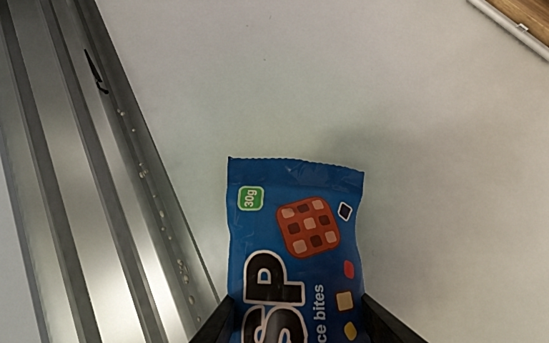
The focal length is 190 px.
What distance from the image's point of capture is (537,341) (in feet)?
0.386

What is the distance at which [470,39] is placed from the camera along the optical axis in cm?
17.1

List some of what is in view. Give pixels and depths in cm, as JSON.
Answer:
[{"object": "white wire shelf", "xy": [495, 14], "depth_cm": 17.2}, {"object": "blue candy bag", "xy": [313, 234], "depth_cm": 7.5}]

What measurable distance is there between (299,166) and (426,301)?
0.404ft

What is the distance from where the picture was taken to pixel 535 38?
0.167m

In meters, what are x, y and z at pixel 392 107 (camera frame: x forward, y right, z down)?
(0.152, 0.094, -0.051)

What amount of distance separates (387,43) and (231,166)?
17.8 centimetres

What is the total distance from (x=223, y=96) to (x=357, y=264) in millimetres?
141

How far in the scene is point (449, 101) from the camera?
0.509 feet

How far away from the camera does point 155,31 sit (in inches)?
6.37

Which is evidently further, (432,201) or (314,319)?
(432,201)

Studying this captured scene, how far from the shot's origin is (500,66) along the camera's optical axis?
16.5 cm

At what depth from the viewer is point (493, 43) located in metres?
0.171

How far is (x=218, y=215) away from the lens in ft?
0.422

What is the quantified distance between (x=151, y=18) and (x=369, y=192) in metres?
0.229

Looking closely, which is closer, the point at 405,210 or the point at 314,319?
the point at 314,319

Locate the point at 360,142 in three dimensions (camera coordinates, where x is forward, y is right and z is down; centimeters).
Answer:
(14.4, 6.5, -2.2)

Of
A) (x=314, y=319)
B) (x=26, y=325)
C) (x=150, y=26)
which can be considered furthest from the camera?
(x=150, y=26)
